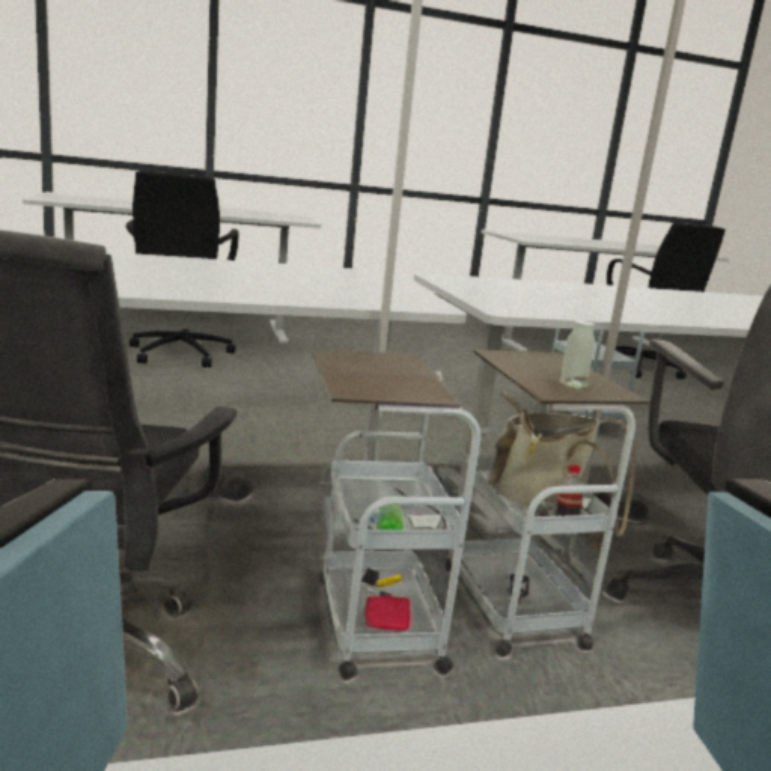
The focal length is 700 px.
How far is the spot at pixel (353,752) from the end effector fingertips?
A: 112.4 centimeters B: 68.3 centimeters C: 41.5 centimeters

C

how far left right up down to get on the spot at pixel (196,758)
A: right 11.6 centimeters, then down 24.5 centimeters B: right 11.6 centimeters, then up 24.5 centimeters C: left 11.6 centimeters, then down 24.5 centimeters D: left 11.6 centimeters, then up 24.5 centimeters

C

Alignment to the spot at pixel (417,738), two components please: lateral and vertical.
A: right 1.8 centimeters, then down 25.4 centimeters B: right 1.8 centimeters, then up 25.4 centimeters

A

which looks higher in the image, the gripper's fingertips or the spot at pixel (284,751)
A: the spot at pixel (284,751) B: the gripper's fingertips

B

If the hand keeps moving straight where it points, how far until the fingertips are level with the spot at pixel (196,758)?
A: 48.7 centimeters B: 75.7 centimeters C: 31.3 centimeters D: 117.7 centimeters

C

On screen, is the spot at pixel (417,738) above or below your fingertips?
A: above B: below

B

